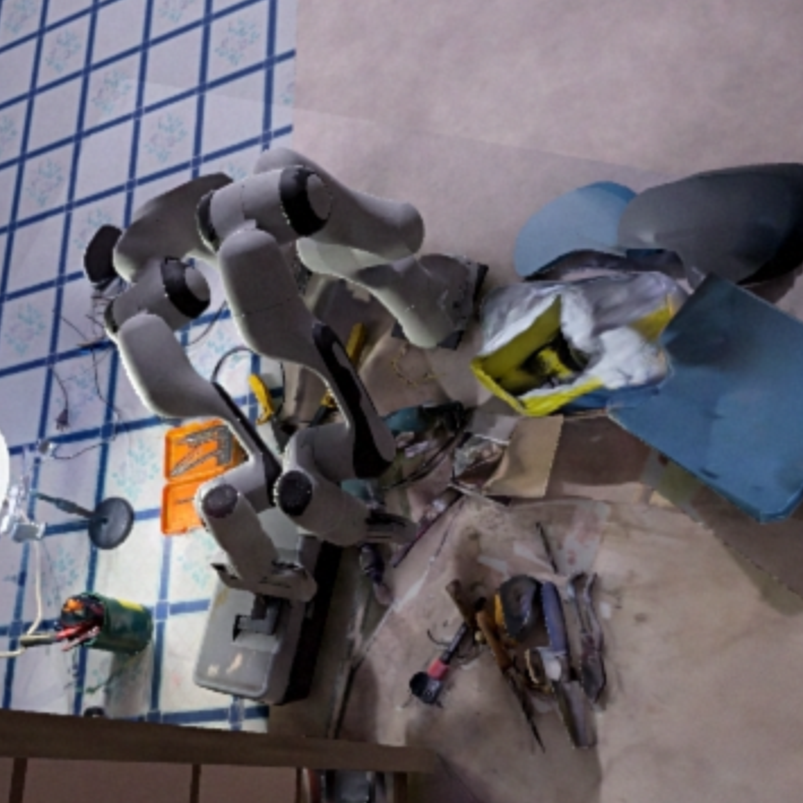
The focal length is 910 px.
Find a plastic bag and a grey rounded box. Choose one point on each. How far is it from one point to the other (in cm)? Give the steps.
Plastic bag: pixel (550, 349), depth ≈ 181.3 cm
Grey rounded box: pixel (240, 641), depth ≈ 178.6 cm
Difference across the image ≈ 84.4 cm
Depth difference = 181.3 - 178.6 = 2.7 cm
Distance = √(difference across the image² + depth difference²) = √(84.4² + 2.7²) = 84.4 cm
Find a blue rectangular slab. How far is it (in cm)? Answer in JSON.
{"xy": [734, 392], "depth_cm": 158.3}
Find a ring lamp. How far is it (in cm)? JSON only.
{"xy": [109, 530], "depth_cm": 220.0}
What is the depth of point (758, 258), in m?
1.696
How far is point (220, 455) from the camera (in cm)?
214.1
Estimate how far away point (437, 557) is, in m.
1.847
